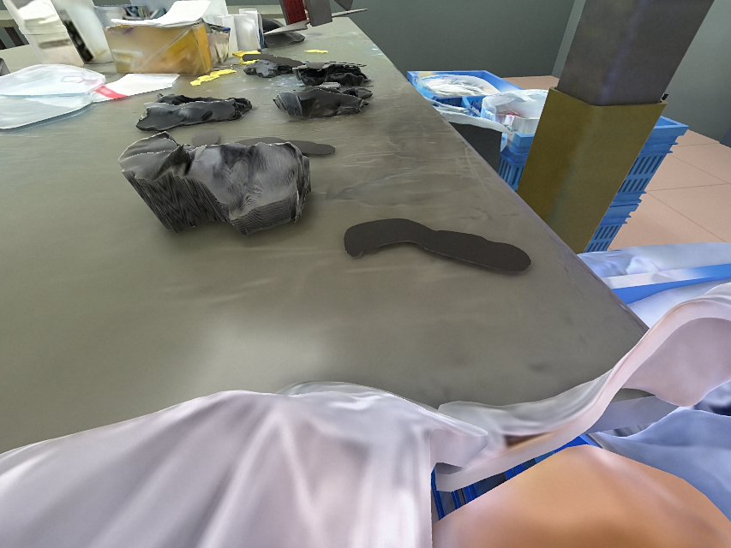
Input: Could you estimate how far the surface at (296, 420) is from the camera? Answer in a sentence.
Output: Its depth is about 96 millimeters.
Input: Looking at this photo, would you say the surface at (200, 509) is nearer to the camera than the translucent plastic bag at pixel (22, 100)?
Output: Yep
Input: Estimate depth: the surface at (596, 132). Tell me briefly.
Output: Around 515 millimeters.
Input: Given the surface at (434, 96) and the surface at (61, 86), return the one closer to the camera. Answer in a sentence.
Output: The nearer one is the surface at (61, 86).
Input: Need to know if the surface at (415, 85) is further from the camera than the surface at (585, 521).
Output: Yep
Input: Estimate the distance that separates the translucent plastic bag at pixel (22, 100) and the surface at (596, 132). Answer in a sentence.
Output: My estimate is 1027 millimeters.
